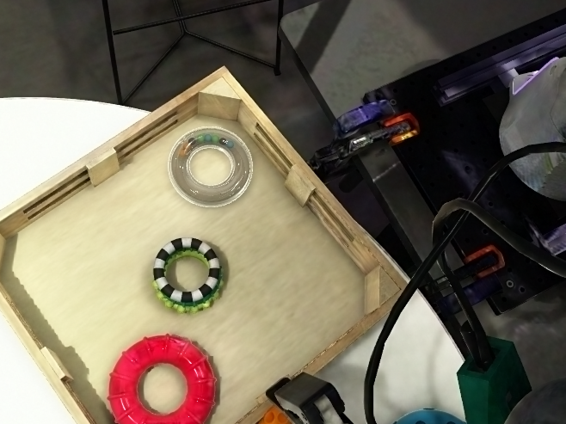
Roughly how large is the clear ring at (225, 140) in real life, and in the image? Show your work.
Physical size ~ 8.4 cm
Opposite edges: (180, 136), (239, 196)
Apparent size = sqrt((239 - 180)**2 + (196 - 136)**2) = 84 px
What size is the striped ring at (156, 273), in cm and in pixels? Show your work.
Physical size ~ 6.0 cm
Opposite edges: (153, 270), (219, 270)
Apparent size = 219 - 153 = 66 px
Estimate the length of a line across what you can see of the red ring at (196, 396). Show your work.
Physical size ~ 9.3 cm
Opposite edges: (109, 383), (214, 394)
Apparent size = sqrt((214 - 109)**2 + (394 - 383)**2) = 106 px
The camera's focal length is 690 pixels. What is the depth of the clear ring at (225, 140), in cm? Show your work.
Distance = focal length * physical size / apparent size = 690 * 8.4 / 84 = 69.0 cm
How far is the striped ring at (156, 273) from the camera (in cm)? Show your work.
Distance = focal length * physical size / apparent size = 690 * 6.0 / 66 = 62.7 cm
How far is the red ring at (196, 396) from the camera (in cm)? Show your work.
Distance = focal length * physical size / apparent size = 690 * 9.3 / 106 = 60.5 cm
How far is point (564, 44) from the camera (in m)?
0.87
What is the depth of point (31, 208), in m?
0.64
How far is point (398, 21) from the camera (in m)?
0.91
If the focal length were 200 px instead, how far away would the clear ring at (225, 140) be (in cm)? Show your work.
Distance = focal length * physical size / apparent size = 200 * 8.4 / 84 = 20.0 cm
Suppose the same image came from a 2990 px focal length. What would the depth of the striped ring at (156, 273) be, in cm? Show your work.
Distance = focal length * physical size / apparent size = 2990 * 6.0 / 66 = 271.8 cm
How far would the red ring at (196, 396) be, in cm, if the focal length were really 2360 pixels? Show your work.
Distance = focal length * physical size / apparent size = 2360 * 9.3 / 106 = 207.1 cm
